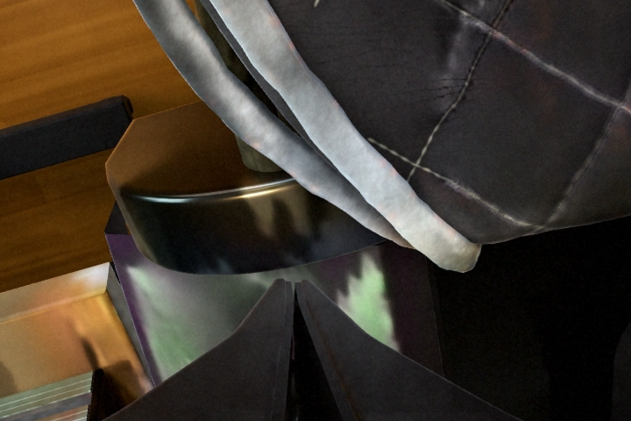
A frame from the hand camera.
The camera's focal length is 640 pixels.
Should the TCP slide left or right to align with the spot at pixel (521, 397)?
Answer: Right.
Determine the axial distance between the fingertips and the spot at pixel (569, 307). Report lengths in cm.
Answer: About 5.5 centimetres.
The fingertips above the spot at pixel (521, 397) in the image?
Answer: Yes.
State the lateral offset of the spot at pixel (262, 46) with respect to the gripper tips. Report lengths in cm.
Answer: 0.6 centimetres left.
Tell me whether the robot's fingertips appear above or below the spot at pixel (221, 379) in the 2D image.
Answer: Above.
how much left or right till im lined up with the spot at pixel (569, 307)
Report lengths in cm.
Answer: 9.2 centimetres right.
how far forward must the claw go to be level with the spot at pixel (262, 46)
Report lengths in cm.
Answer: About 5.0 centimetres.
